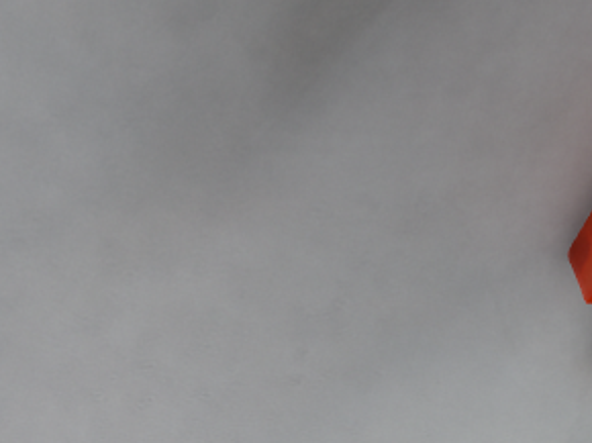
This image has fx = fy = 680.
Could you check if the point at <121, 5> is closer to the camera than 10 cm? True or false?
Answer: False.
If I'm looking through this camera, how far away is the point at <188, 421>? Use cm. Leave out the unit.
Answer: 23.4
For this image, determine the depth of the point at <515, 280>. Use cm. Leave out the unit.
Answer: 21.3
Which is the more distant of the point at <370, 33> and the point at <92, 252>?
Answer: point at <92, 252>
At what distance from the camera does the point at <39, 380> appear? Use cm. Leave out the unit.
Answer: 21.1
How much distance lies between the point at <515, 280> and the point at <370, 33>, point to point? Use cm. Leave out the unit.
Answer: 9.8
